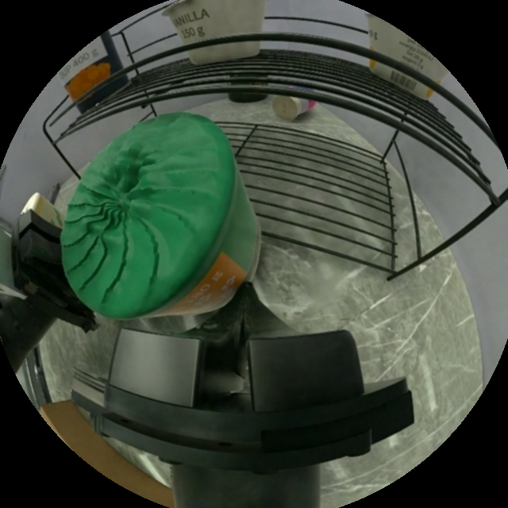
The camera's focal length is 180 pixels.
does the gripper need to shift right to line up with the black wire rack located at (262, 58)
Write 1 for yes and 0 for no. -> 1
How much more must the gripper move forward for its fingers to be level with the black wire rack located at (262, 58)? -> roughly 4.3 inches
Would moving the gripper 1.6 inches in its pointing direction leave it still before the point at (385, 265)? Write 1 for yes and 0 for no. -> 0
Which of the point at (356, 89) and the point at (435, 195) is closer to the fingertips of the robot arm? -> the point at (356, 89)
